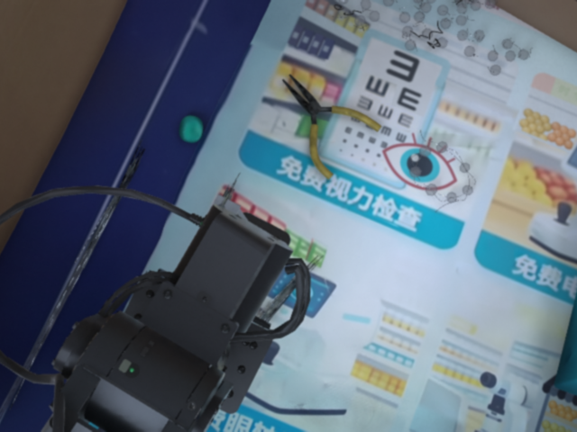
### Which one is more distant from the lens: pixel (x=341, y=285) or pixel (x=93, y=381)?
Pixel (x=341, y=285)

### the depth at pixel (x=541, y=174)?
About 1.009 meters

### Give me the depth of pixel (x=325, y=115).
About 1.003 meters

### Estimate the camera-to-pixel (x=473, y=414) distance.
About 0.925 meters

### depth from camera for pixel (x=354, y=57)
About 1.027 meters

